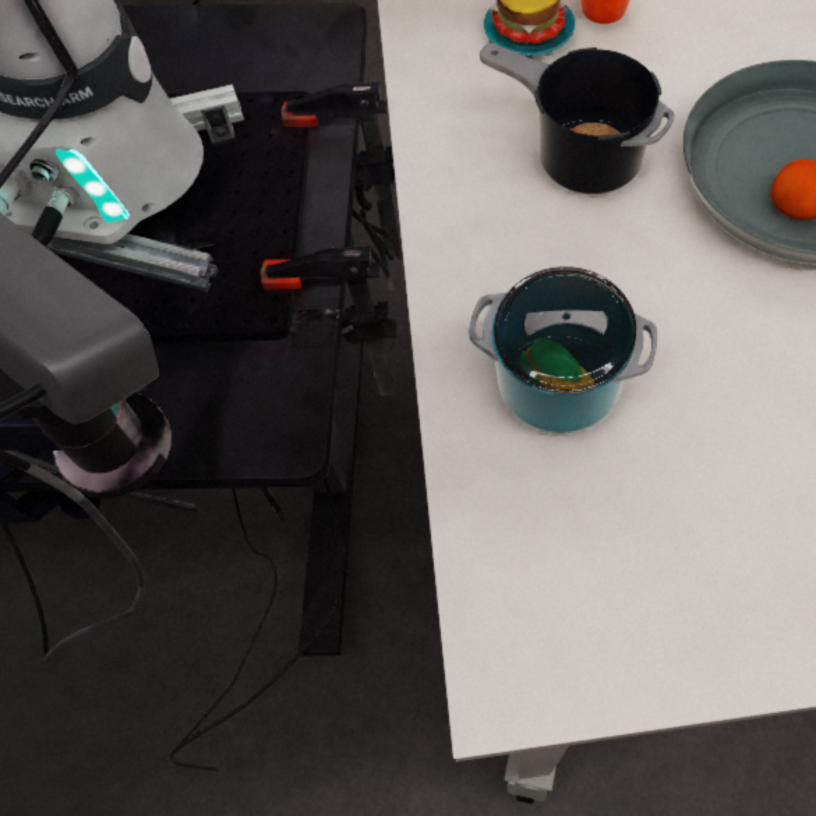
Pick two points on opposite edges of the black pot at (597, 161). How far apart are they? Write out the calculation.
Actual span ≈ 11.7 cm
Opposite edges: (538, 125), (642, 64)
Span in the image = √((642 - 538)² + (125 - 64)²) = 121 px
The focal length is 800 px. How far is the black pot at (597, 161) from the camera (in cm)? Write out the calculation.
Depth = focal length × actual span / span in the image = 800 × 11.7 / 121 = 77.4 cm
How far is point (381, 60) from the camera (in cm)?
196.1
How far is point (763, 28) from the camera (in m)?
0.900
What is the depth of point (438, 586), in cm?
62.9
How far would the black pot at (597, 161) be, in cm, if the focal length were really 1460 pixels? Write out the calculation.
Depth = focal length × actual span / span in the image = 1460 × 11.7 / 121 = 141.2 cm
